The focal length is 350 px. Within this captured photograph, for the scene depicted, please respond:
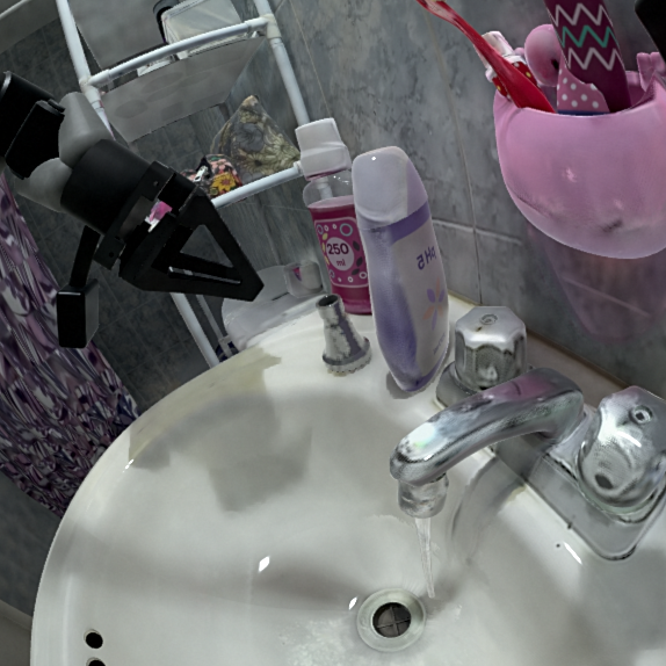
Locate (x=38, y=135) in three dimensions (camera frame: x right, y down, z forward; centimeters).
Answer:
(-19.3, -13.9, 14.9)

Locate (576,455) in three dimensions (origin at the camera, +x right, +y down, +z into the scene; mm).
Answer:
(123, 59, 139)

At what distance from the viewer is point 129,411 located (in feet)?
3.77

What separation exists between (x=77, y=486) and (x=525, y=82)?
1.80 meters

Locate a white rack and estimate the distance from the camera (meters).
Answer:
[110, 48], 0.459 meters

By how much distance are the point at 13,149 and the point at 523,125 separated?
30.7cm

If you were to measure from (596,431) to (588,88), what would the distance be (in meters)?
0.15

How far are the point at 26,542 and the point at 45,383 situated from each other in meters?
0.74

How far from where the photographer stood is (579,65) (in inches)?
3.51

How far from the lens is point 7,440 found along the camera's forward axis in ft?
3.08

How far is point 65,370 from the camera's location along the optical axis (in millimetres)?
993

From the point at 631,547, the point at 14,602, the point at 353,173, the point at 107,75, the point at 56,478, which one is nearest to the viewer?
the point at 631,547

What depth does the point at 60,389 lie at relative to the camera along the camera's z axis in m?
0.98

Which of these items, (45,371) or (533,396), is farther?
(45,371)

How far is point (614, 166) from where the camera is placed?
0.321 ft

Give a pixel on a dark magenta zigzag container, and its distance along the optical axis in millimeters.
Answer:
[576,55], 87 millimeters

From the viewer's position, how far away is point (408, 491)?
4.97 inches

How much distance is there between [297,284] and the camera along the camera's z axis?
0.65 meters

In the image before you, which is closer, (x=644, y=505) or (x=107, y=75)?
(x=644, y=505)

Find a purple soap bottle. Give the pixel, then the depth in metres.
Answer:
(382, 176), 0.173 metres

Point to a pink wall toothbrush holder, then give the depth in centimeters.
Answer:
(614, 203), 10.7 centimeters
